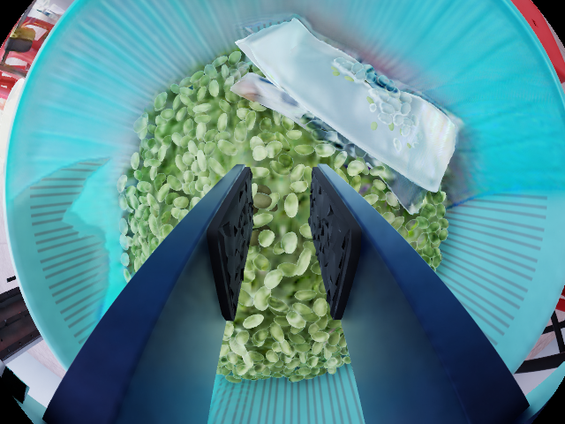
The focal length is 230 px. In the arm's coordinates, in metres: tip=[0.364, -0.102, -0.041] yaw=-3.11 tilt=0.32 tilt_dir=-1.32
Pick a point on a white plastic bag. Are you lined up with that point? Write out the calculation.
White plastic bag: pixel (315, 87)
Going straight down, the gripper lands at: (286, 193)
Gap right in the image: about 0.021 m
Gap up in the image: about 0.079 m
Image right, in the arm's axes = (cos(yaw), sin(yaw)) = (cos(-3.11), sin(-3.11)) = (-1.000, -0.032)
Image up, in the arm's axes = (-sin(yaw), cos(yaw)) = (0.032, -1.000)
Move = gap right * image right + gap up * image up = 0.021 * (-1.000, -0.032) + 0.079 * (0.032, -1.000) = (-0.018, -0.080) m
Target = tip + move = (0.364, -0.102) + (-0.018, -0.080) = (0.346, -0.182) m
Length of the move = sqrt((-0.018)^2 + (-0.080)^2) = 0.082 m
Lined up (within 0.02 m)? 0.082 >= 0.02, so no
